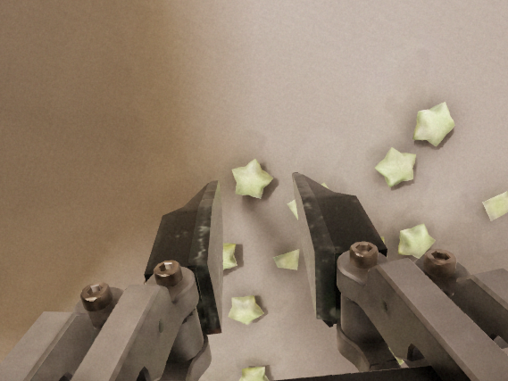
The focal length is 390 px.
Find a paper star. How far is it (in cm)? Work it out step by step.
Location: (251, 178)
Edges: (238, 167), (262, 194)
Size in the image = sqrt((262 - 238)^2 + (194 - 167)^2) = 36 px
Physical size ≈ 1.4 cm
Depth = focal length * physical size / size in the image = 390 * 1.4 / 36 = 15.2 cm
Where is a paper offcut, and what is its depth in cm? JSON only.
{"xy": [279, 260], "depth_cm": 16.8}
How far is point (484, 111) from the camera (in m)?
0.148
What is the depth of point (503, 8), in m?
0.135
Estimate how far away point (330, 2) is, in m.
0.133
